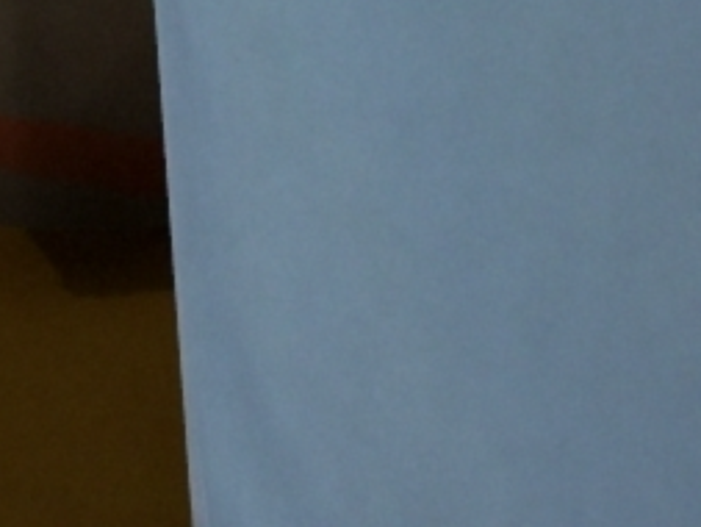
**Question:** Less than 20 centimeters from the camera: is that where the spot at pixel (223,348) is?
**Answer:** yes

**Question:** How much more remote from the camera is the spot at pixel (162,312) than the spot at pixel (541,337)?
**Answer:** Around 13.2 centimeters, I think.

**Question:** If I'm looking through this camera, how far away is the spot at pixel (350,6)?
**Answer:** Estimated at 8.1 centimeters.

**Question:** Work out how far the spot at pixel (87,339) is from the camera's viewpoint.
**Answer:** 20.1 centimeters or so.

